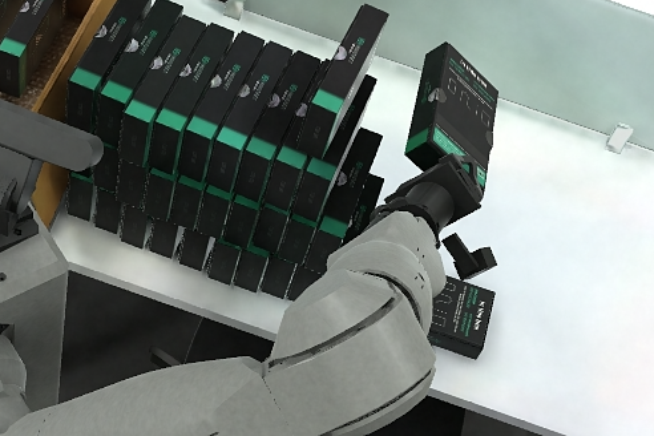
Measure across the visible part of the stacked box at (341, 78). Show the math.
Real span ≈ 22.4 cm
Endpoints: (304, 152), (377, 9)
Span in pixels = sqrt((377 - 304)^2 + (152 - 9)^2) = 161 px
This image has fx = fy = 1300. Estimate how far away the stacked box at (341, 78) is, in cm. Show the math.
Depth = focal length * real span / span in pixels = 1300 * 22.4 / 161 = 180.9 cm
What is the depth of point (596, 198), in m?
2.224
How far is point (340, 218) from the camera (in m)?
1.837
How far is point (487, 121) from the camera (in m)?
1.661
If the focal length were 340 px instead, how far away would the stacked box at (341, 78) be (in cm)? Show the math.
Depth = focal length * real span / span in pixels = 340 * 22.4 / 161 = 47.3 cm
